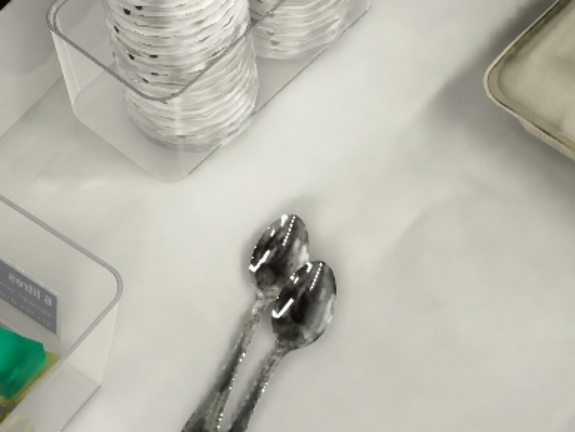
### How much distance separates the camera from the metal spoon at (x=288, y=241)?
1.35 m

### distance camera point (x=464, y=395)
1.30 m

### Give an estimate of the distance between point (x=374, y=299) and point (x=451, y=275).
0.05 m

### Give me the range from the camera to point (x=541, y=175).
1.39 m

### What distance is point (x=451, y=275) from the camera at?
1.35 m

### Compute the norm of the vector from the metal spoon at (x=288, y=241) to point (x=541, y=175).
0.17 m

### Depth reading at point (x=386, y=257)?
1.36 m

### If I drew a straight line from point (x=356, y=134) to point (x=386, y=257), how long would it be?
0.10 m

